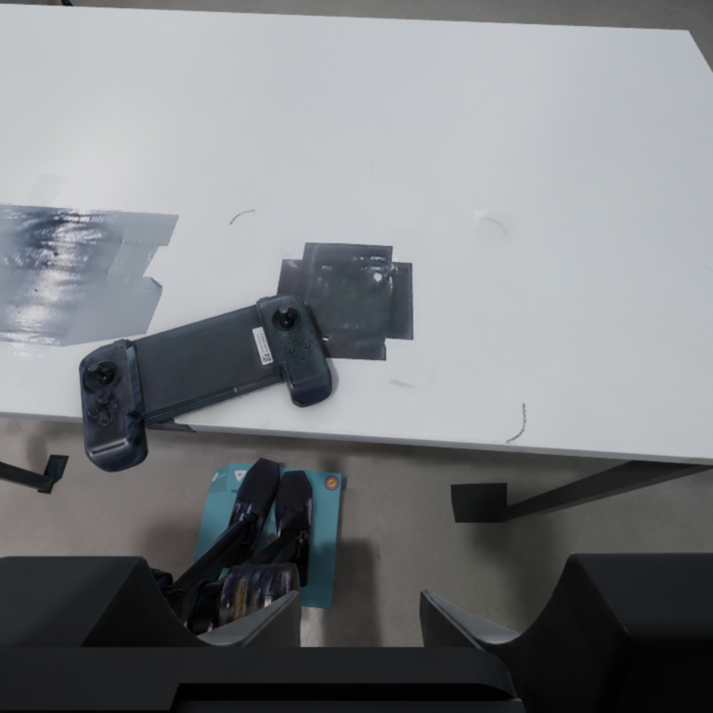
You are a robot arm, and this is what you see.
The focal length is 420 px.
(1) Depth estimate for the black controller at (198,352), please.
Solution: I'd say 41.0 cm.
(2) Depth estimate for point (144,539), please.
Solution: I'd say 103.7 cm.
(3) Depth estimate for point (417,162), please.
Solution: I'd say 56.3 cm.
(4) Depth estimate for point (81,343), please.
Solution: I'd say 43.0 cm.
